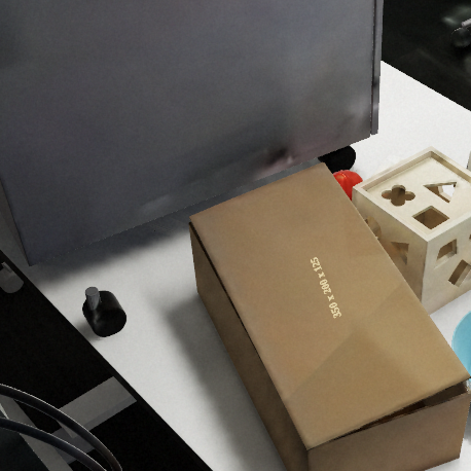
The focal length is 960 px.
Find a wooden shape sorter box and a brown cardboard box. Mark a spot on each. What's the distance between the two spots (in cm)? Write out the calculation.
Wooden shape sorter box: pixel (437, 263), depth ≈ 123.2 cm
Brown cardboard box: pixel (280, 252), depth ≈ 118.3 cm
Offset across the image ≈ 20.3 cm
Depth offset = 123.2 − 118.3 = 4.9 cm
Total distance = √(offset across the image² + depth offset²) = √(20.3² + 4.9²) = 20.9 cm
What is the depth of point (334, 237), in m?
1.181
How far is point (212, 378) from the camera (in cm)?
124.1
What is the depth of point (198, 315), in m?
1.318
